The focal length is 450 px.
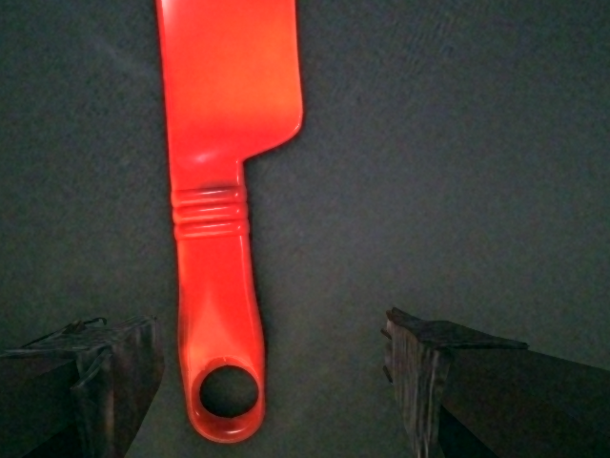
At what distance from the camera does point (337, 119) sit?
0.13 metres

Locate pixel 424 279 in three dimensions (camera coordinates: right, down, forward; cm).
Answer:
(3.8, 1.6, 14.1)

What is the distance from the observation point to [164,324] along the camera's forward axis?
0.14 m

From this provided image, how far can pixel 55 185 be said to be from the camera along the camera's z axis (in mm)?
132

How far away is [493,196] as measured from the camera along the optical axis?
0.456 ft

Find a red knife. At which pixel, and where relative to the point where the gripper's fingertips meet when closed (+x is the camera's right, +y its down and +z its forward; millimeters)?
(226,89), offset (-16, -62, 30)

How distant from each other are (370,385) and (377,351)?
11 millimetres

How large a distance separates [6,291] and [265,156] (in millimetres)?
90

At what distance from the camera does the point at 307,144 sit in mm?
135

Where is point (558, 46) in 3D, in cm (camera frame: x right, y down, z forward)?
(7.6, -5.5, 13.5)

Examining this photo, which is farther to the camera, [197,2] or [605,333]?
[605,333]

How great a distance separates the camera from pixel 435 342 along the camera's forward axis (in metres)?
0.07

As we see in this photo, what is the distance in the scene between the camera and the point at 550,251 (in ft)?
0.47

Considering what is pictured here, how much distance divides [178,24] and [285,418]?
12.4cm

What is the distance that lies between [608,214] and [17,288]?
7.27 inches

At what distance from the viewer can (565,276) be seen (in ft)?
0.47
